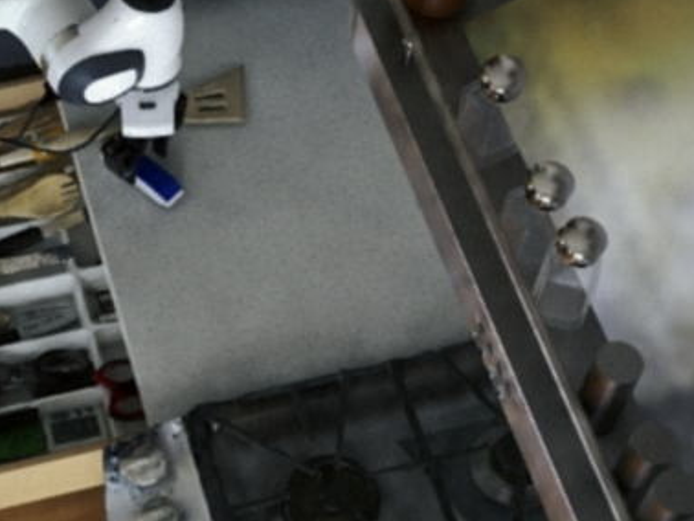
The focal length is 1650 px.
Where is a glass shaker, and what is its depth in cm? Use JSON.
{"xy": [562, 305], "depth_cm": 117.3}
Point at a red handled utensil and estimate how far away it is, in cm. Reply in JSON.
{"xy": [116, 387], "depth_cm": 220.0}
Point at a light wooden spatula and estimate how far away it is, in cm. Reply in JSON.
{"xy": [230, 109], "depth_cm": 231.6}
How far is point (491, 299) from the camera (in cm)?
121.3
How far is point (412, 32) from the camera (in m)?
1.308
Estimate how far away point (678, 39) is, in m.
1.163
